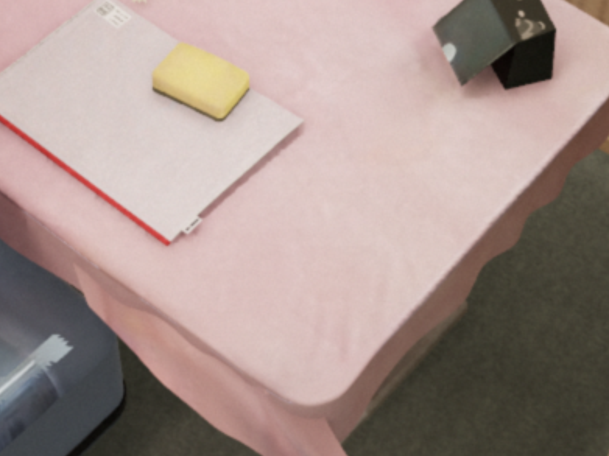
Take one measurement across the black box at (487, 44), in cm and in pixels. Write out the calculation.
Real size ≈ 13.9 cm
Endpoints: (450, 64), (547, 15)
Apparent size = √((547 − 450)² + (64 − 15)²) = 109 px
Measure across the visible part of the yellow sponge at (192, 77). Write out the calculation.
Real size ≈ 11.5 cm
Endpoints: (160, 62), (241, 100)
Apparent size = √((241 − 160)² + (100 − 62)²) = 89 px
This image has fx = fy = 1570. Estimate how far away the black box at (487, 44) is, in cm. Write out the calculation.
Distance from the camera = focal length × real size / apparent size = 1570 × 13.9 / 109 = 200.2 cm
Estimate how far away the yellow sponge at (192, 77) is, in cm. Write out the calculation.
Distance from the camera = focal length × real size / apparent size = 1570 × 11.5 / 89 = 202.9 cm
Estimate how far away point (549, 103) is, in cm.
202.9
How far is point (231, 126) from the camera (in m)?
1.98
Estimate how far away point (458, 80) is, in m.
2.01
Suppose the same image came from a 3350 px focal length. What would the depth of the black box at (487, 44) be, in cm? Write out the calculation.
Distance from the camera = focal length × real size / apparent size = 3350 × 13.9 / 109 = 427.2 cm
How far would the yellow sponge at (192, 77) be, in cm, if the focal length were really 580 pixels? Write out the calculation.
Distance from the camera = focal length × real size / apparent size = 580 × 11.5 / 89 = 74.9 cm
